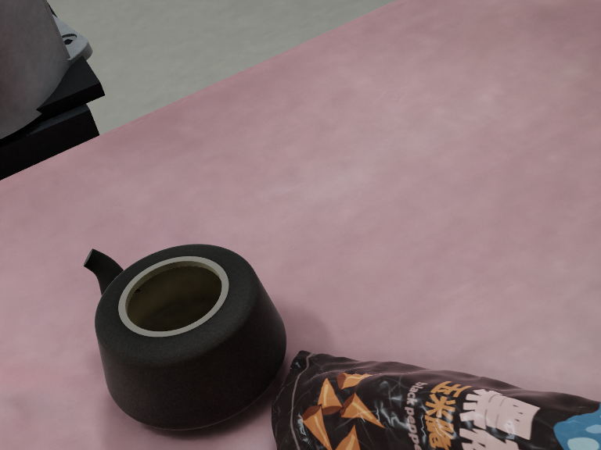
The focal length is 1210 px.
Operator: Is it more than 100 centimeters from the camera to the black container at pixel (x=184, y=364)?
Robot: no
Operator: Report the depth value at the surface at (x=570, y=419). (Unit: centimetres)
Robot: 54.0
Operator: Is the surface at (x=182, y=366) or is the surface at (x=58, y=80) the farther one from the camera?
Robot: surface at (x=58, y=80)
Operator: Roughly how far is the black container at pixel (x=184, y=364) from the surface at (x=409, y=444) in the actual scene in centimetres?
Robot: 11.9
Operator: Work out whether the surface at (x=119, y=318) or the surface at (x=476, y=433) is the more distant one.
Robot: surface at (x=119, y=318)
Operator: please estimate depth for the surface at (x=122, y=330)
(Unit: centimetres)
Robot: 60.6
